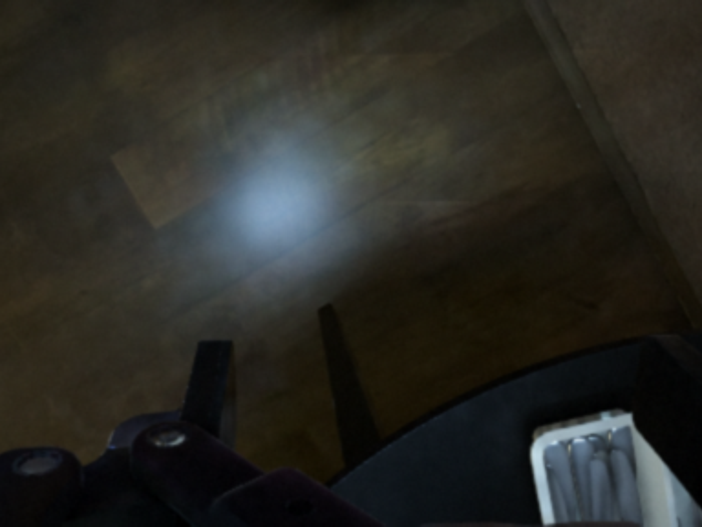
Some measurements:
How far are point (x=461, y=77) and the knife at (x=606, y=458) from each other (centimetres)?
82.6 centimetres.
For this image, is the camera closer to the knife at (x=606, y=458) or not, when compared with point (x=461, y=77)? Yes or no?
Yes.
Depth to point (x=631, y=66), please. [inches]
51.4 inches.
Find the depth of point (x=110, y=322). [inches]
51.3 inches.
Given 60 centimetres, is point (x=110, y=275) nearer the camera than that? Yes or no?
No.
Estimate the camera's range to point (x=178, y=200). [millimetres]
1279 millimetres.
